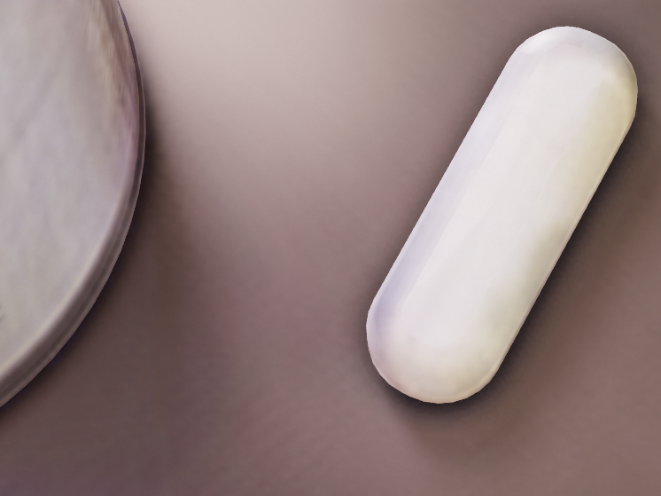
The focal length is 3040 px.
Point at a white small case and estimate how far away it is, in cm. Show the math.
Location: (490, 232)
Opposite edges: (403, 392), (601, 36)
Apparent size = sqrt((601 - 403)^2 + (392 - 36)^2) = 407 px
Physical size ≈ 6.9 cm
Distance = focal length * physical size / apparent size = 3040 * 6.9 / 407 = 51.5 cm
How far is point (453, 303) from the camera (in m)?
0.493
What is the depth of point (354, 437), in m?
0.504
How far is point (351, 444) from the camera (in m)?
0.504
